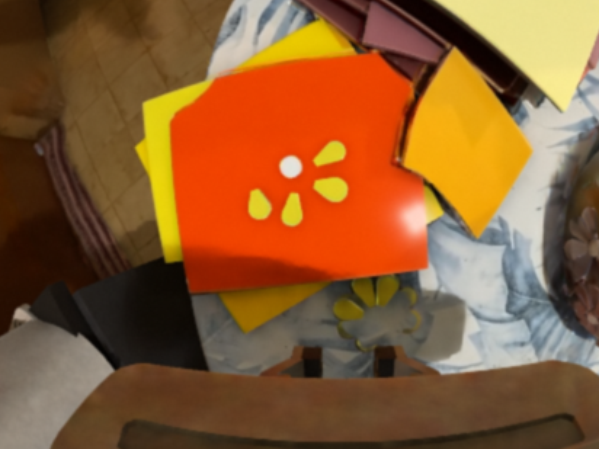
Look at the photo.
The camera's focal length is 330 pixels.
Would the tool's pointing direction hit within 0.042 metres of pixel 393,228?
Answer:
No.
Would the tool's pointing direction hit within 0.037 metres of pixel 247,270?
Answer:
No.
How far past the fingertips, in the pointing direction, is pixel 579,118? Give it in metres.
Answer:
0.037 metres.
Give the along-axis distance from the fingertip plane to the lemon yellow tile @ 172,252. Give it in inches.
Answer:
1.0 inches.
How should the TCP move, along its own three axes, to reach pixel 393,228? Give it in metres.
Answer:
Right: 0.025 metres, up: 0.067 metres and forward: 0.022 metres.
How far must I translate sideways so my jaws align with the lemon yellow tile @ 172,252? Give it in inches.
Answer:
Left: 4.3 inches.
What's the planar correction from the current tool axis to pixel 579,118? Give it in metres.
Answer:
Right: 0.174 metres and up: 0.151 metres.
